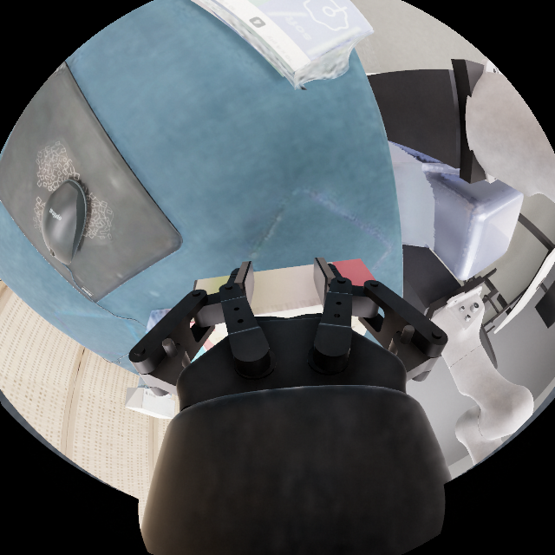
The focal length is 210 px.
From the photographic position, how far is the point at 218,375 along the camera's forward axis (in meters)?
0.063

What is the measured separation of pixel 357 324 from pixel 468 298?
1.634ft

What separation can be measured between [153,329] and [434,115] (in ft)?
1.234

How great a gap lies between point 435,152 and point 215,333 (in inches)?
14.51

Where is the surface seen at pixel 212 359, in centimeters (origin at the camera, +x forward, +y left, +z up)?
(7.0, 2.4, -3.0)

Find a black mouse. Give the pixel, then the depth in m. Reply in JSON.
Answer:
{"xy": [66, 203], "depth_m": 0.123}

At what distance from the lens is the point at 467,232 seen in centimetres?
26.0

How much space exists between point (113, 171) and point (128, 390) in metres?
0.516

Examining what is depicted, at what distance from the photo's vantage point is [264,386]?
0.059m

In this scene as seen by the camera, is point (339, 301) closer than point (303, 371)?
No

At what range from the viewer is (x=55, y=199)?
0.377ft

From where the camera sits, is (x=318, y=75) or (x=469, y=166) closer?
(x=318, y=75)

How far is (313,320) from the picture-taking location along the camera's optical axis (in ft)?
0.287

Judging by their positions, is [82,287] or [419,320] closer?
[419,320]

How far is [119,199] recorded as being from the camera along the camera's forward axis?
0.531 feet

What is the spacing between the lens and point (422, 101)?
0.168m

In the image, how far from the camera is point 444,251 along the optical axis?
0.362 metres

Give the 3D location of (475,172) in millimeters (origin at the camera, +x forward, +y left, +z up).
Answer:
(166, -268, 143)
